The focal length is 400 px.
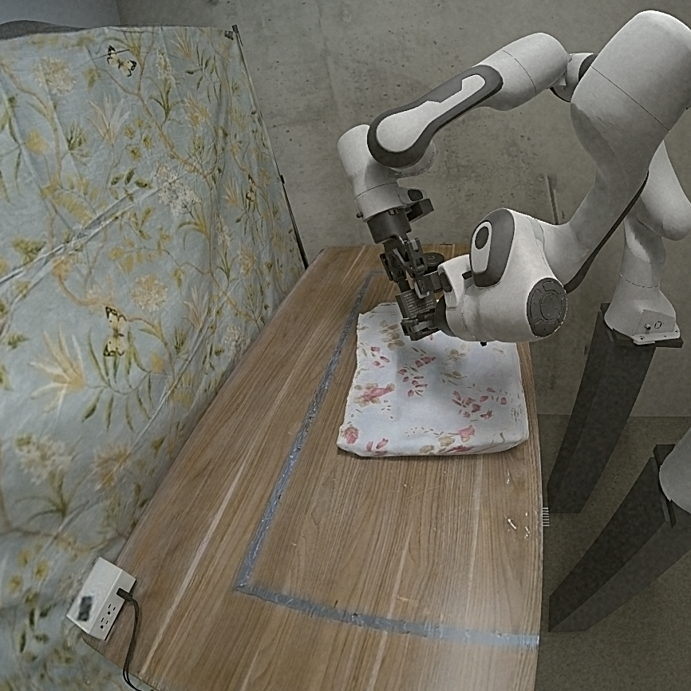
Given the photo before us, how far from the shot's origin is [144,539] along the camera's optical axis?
0.627 m

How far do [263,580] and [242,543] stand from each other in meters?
0.082

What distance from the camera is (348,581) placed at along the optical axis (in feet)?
1.731

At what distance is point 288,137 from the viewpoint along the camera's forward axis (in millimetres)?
1318

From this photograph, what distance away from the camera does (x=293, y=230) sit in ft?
4.619

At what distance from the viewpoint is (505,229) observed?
0.447 metres

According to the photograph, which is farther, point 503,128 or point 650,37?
point 503,128

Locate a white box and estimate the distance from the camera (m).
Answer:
[91, 606], 0.470 m

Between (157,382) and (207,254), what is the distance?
0.341 m

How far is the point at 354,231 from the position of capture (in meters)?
1.487

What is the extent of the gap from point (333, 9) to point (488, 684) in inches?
66.66

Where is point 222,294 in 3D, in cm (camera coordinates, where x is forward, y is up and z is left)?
(94.7, 12.6, 30.7)

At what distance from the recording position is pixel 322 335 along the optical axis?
1062mm

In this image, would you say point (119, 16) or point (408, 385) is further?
point (119, 16)

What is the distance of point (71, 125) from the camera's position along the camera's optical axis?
46.5 centimetres

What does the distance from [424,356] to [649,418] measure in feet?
5.168

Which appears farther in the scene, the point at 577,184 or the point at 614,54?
the point at 577,184

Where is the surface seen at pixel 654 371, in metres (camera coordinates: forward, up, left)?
(1.418, -0.113, -1.409)
